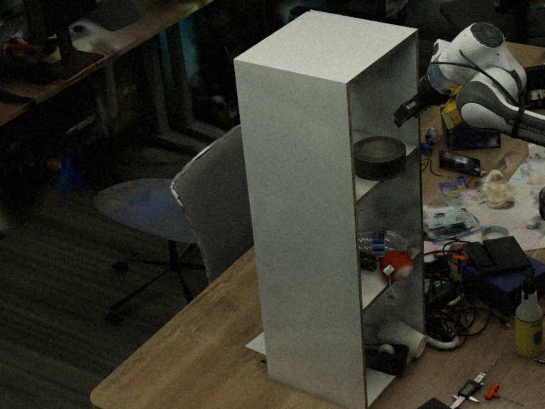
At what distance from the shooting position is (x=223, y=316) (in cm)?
337.8

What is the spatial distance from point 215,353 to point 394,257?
63.5 centimetres

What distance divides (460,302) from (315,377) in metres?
0.54

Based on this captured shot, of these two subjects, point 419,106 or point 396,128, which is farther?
point 396,128

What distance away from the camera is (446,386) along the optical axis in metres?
3.04

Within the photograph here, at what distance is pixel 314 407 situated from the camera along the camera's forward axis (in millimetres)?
3014

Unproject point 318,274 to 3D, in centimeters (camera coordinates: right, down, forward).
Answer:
(10.9, 16.6, 283.3)

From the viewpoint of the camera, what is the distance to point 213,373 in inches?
124.56

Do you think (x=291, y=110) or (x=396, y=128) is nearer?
(x=291, y=110)

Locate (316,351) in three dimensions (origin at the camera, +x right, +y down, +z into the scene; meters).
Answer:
(0.110, 0.364, 2.965)

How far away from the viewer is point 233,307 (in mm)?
3412

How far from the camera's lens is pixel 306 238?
9.180 feet

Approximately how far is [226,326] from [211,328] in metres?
0.04

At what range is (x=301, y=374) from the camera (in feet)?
9.98

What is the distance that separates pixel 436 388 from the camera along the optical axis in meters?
3.04

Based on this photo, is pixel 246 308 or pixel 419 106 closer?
pixel 419 106

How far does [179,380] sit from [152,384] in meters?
0.07
